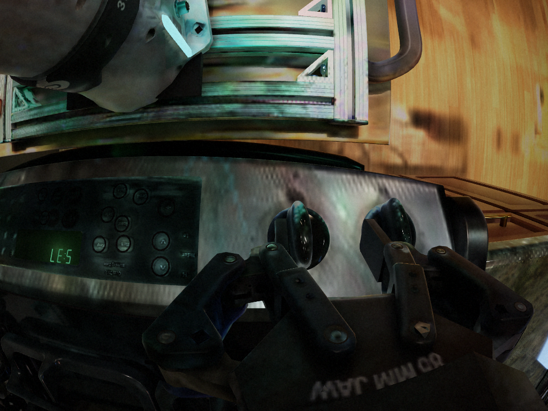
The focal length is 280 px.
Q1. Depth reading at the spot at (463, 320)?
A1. roughly 9.7cm

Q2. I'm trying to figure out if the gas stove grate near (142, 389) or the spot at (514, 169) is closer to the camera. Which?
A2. the gas stove grate near (142, 389)

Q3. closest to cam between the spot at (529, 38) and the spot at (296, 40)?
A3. the spot at (296, 40)

